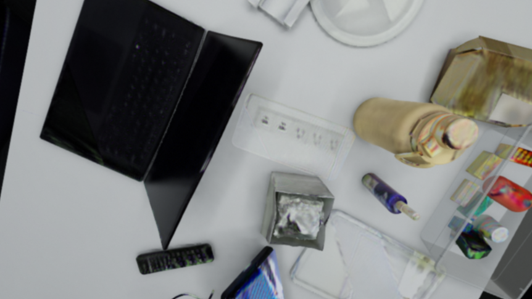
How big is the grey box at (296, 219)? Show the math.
Physical size ≈ 15.6 cm
Edge pixels: (292, 246), (304, 174)
Size in pixels = √((304 − 292)² + (246 − 174)²) = 73 px
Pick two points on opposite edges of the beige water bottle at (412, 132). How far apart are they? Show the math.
Physical size ≈ 9.2 cm
Edge pixels: (399, 160), (426, 103)
Size in pixels = √((426 − 399)² + (160 − 103)²) = 63 px
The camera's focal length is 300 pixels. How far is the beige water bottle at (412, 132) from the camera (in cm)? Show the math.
Distance from the camera = focal length × physical size / size in pixels = 300 × 9.2 / 63 = 43.8 cm
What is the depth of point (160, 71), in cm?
59.1
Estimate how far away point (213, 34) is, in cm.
55.0
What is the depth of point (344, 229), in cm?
68.6
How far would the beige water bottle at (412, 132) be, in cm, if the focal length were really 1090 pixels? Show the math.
Distance from the camera = focal length × physical size / size in pixels = 1090 × 9.2 / 63 = 159.2 cm
